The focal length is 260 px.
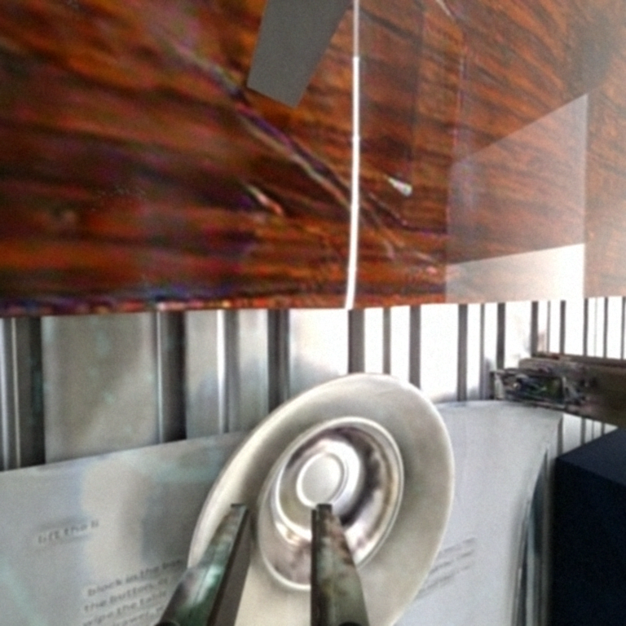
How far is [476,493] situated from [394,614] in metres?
0.100

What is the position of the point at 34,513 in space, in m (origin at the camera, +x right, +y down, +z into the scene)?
(-0.084, 0.060, 0.078)

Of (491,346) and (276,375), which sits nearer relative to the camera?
(276,375)

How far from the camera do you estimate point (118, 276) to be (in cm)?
8.6

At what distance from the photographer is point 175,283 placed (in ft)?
0.306

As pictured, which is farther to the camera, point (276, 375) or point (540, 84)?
point (540, 84)

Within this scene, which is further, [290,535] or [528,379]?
[528,379]

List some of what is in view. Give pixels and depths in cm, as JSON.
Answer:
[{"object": "sheet", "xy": [502, 403], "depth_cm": 17.0}]

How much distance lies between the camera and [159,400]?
0.094 metres

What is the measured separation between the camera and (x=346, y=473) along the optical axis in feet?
0.385

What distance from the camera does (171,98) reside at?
0.093 m

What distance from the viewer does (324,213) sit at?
4.68 inches

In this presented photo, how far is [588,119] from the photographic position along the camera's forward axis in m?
0.221

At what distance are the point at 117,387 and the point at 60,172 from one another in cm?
7.0

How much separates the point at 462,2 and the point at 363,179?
0.137m

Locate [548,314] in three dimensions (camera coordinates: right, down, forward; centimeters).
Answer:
(18.6, 0.1, 20.6)

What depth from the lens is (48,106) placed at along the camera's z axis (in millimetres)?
79

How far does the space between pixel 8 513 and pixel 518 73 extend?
13.22 inches
